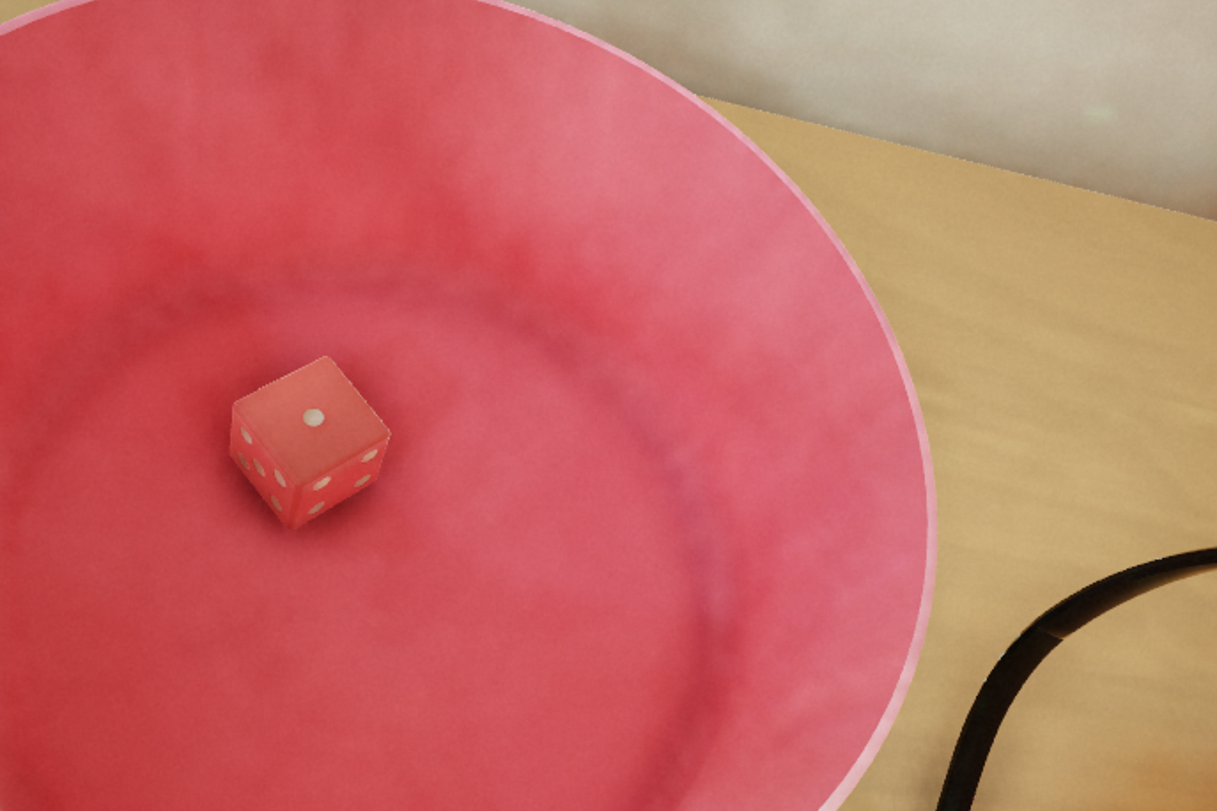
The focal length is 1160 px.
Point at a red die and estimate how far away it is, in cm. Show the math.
Location: (293, 463)
Edge pixels: (246, 476), (367, 403)
Size in the image = sqrt((367 - 246)^2 + (476 - 403)^2) = 141 px
True size ≈ 1.9 cm
Depth = focal length * true size / size in the image = 1160 * 1.9 / 141 = 15.6 cm
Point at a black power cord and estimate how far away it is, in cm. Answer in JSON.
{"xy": [1053, 624], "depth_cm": 14.7}
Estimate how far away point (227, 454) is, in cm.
15.8
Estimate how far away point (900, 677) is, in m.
0.12
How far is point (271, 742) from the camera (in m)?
0.14
